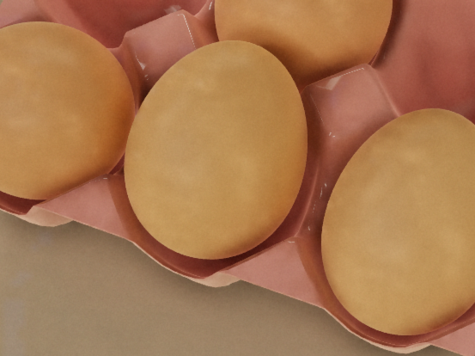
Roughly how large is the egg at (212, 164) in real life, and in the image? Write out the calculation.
Real span ≈ 4.9 cm
Endpoints: (183, 254), (253, 43)
Span in the image = √((253 − 183)² + (254 − 43)²) = 222 px
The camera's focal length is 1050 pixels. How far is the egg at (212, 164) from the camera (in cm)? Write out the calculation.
Distance = focal length × real span / span in the image = 1050 × 4.9 / 222 = 23.2 cm
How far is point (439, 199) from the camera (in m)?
0.213
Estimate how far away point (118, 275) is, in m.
0.272
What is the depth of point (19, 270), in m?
0.274
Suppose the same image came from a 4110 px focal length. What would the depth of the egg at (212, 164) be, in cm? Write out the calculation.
Distance = focal length × real span / span in the image = 4110 × 4.9 / 222 = 90.7 cm
